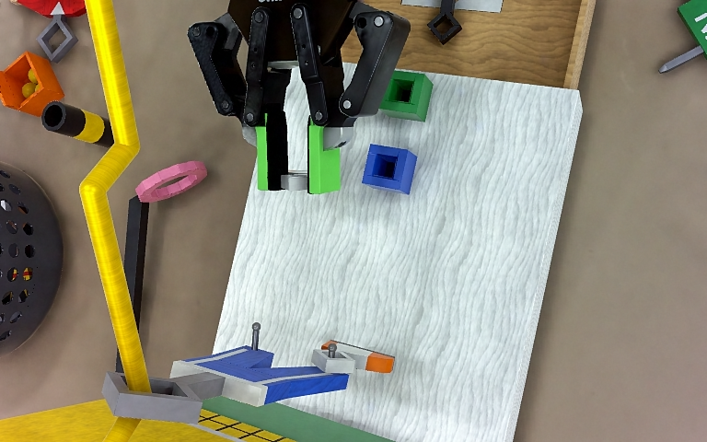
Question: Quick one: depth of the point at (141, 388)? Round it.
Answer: ~27 cm

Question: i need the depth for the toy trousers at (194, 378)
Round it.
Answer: ~31 cm

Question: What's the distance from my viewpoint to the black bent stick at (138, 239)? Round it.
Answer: ~60 cm

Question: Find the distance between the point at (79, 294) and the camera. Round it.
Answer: ~66 cm

